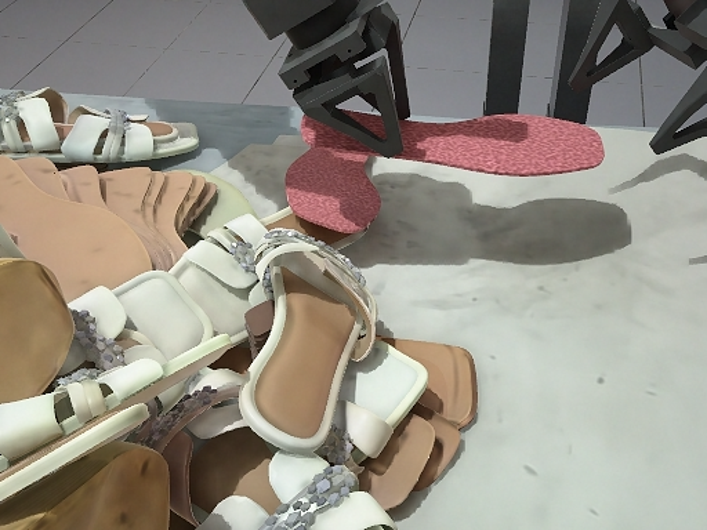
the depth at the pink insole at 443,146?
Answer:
610 millimeters
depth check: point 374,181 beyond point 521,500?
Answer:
Yep
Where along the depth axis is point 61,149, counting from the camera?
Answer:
749 millimeters
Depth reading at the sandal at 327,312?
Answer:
553 millimeters
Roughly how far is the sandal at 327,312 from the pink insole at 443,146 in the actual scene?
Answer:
162 millimeters
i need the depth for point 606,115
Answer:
2300 millimeters
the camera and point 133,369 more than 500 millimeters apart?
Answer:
Nope
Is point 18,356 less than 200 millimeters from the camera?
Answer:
Nope
